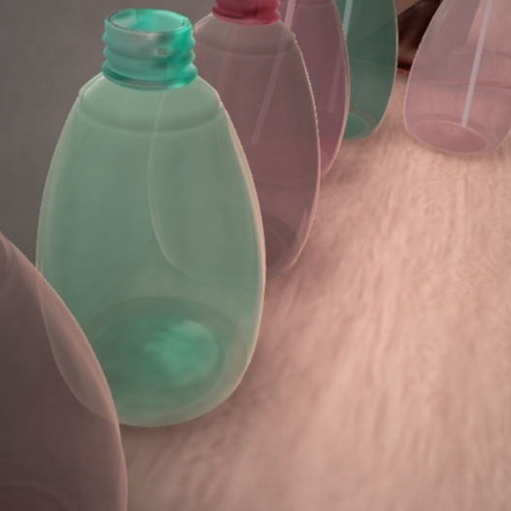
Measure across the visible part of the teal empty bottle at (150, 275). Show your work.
True span: about 14.0 cm
Opposite edges: (150, 8), (150, 427)
Apparent span = 427 - 8 = 419 px
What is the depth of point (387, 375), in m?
0.257
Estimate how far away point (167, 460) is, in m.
0.213
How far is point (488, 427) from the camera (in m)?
0.240
